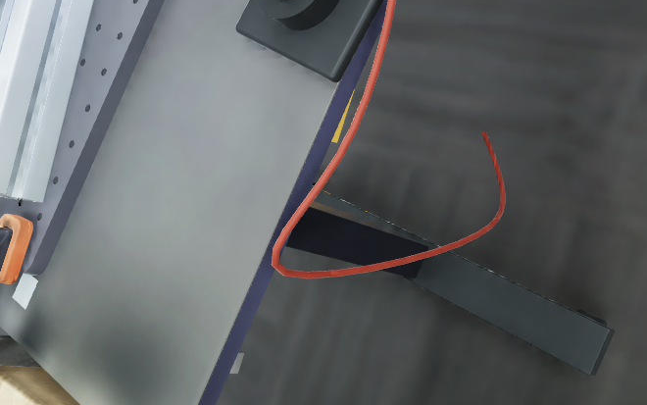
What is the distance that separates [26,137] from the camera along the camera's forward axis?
49.0 cm

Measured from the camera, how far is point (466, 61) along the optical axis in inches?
48.32

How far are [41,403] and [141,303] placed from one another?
10.0 cm

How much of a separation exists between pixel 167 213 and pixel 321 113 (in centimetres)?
11.5

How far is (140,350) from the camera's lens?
0.429 metres

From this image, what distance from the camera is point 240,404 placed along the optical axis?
135.2 centimetres

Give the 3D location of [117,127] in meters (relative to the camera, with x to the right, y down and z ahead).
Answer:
(-0.132, -0.048, 0.483)

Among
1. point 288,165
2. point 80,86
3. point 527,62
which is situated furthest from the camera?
point 527,62

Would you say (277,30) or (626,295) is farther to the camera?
(626,295)

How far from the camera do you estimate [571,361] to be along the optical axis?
3.135ft

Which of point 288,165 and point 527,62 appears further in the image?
point 527,62

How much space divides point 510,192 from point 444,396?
1.048ft

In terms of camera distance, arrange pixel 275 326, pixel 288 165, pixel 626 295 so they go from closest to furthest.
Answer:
1. pixel 288 165
2. pixel 626 295
3. pixel 275 326

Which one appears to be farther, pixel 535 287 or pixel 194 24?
pixel 535 287

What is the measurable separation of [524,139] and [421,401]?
0.427 meters

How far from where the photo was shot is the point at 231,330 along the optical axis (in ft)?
1.300

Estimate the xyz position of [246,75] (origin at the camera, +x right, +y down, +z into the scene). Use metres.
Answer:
(-0.044, -0.072, 0.426)

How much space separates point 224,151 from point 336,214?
51.3 cm

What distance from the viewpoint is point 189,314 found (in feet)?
1.357

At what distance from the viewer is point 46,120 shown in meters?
0.486

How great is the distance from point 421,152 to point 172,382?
2.901 ft

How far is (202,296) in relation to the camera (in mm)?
411

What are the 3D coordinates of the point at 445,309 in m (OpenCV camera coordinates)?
(0.187, 0.163, 1.159)
